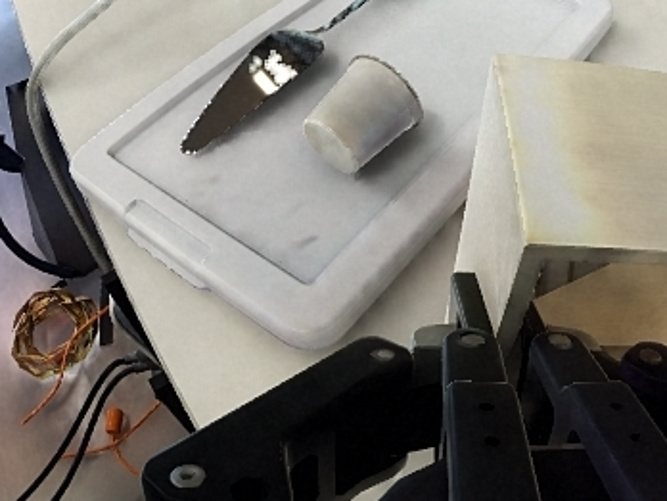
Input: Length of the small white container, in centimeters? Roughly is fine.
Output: Approximately 6cm.
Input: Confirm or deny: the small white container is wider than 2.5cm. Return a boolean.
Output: True
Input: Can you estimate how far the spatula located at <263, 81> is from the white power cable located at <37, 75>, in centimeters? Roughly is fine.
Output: My estimate is 19cm.
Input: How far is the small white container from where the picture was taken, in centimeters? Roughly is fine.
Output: The depth is 29cm.
